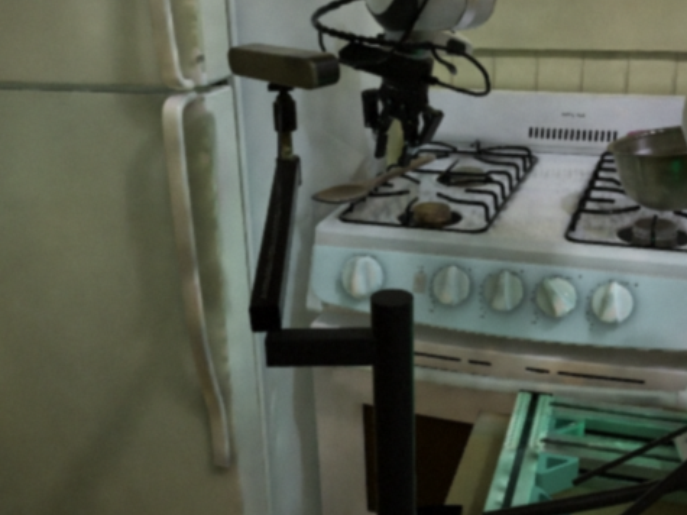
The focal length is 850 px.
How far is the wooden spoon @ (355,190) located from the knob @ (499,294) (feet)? 1.0
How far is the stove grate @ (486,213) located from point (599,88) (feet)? 1.7
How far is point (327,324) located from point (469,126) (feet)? 1.9
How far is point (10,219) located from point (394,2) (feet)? 1.9
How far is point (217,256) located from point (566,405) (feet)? 1.5
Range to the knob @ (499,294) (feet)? 3.7
